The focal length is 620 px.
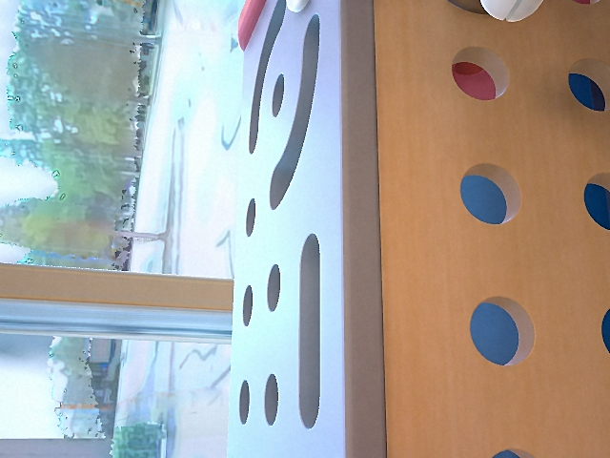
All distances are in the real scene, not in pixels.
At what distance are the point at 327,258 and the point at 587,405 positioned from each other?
7.0 centimetres

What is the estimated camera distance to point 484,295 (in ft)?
0.492

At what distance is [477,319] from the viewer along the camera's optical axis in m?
0.357

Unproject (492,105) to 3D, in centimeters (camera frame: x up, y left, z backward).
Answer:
(3.3, -5.0, -16.6)

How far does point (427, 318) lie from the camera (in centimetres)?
14.6

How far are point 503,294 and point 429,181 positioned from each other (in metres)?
0.033

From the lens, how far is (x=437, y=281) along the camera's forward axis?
149mm

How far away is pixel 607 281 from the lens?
15.7cm

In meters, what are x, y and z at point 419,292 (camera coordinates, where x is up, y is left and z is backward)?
(-0.015, -0.027, -0.147)

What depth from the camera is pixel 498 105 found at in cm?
16.6

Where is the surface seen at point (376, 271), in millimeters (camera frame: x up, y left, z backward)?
(-10, -17, -145)

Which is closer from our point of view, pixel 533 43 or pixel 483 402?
pixel 483 402

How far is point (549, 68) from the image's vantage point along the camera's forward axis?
173mm

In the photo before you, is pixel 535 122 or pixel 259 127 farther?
pixel 259 127

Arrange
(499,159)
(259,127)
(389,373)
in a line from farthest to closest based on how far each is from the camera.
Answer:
(259,127) → (499,159) → (389,373)

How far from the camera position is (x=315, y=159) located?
0.565 ft

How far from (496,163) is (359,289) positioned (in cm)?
5.1

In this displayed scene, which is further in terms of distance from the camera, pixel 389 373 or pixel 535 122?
pixel 535 122

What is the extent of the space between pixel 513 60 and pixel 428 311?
0.076 metres

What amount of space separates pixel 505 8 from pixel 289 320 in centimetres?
10.0

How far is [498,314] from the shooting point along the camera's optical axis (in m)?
0.340

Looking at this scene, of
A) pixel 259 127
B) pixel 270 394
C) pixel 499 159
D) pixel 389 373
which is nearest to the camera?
pixel 389 373

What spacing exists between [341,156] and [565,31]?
80mm
